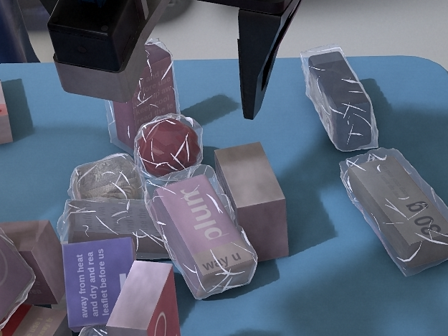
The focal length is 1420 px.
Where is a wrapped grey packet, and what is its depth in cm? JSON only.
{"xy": [403, 217], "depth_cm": 78.0}
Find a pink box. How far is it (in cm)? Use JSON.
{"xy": [225, 253], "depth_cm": 75.1}
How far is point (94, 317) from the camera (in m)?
0.714
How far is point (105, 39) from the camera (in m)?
0.581
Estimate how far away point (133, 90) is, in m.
0.614
